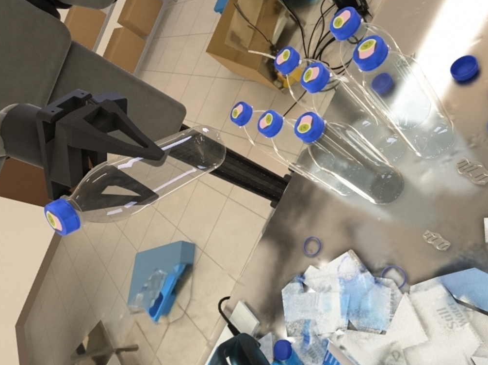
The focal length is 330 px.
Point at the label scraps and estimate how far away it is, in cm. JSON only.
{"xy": [330, 313], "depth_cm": 46.1}
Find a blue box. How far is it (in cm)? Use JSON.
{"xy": [166, 279], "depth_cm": 213.0}
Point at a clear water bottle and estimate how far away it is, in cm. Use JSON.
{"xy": [102, 200], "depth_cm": 27.1}
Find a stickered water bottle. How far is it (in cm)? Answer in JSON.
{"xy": [404, 96], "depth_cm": 31.7}
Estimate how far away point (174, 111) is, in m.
0.773
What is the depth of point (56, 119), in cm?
28.1
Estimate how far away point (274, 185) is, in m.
1.246
